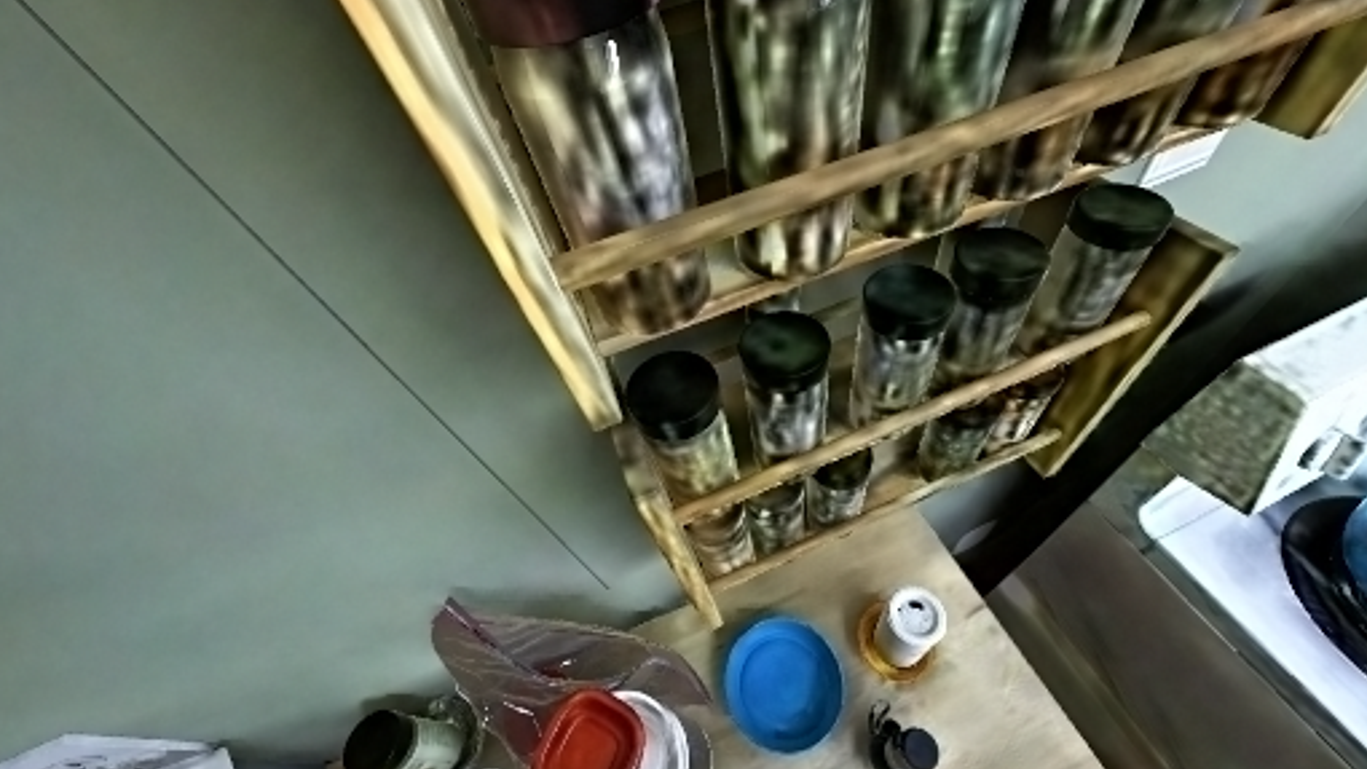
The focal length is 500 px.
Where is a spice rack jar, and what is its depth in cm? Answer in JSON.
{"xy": [574, 6], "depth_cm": 9.6}
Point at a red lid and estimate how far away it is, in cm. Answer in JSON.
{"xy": [582, 743], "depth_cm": 33.0}
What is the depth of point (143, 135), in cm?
15.2
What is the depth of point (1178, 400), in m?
0.872
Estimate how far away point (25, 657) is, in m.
0.277
